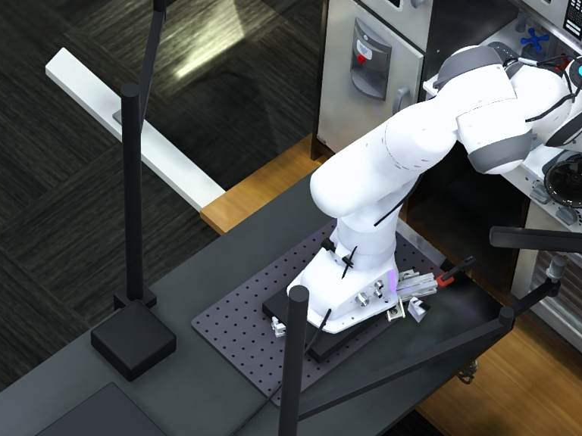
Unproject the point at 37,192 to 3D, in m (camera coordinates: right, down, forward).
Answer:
(-0.615, -0.062, 5.060)

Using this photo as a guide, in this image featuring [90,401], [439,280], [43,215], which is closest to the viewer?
[90,401]

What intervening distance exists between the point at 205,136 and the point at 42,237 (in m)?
0.503

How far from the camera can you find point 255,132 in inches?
205.11

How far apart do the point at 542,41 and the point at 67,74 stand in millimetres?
1408

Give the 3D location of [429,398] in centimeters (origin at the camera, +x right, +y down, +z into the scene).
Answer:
(29.4, 38.5, 443.5)

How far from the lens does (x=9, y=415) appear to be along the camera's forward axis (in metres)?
3.856

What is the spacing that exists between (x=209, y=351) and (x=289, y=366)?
0.556 m

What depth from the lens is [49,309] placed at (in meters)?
4.850

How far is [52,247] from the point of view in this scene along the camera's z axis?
195.26 inches

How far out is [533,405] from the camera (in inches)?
174.65

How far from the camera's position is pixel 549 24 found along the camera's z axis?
4.120 m

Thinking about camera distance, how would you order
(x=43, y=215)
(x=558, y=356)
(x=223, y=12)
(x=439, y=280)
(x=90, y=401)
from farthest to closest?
1. (x=223, y=12)
2. (x=43, y=215)
3. (x=558, y=356)
4. (x=439, y=280)
5. (x=90, y=401)

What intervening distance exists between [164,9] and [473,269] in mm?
1070

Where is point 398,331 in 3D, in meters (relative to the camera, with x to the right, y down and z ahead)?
(0.208, 0.218, 4.012)

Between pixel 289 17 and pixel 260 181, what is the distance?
813 millimetres

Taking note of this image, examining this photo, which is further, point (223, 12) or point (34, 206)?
point (223, 12)

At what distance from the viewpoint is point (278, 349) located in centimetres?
395.8

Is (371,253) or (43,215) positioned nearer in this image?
(371,253)

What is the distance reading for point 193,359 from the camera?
155.48 inches

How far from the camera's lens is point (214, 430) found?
385.5 cm

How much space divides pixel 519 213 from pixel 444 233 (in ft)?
0.599

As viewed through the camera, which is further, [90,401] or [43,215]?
[43,215]
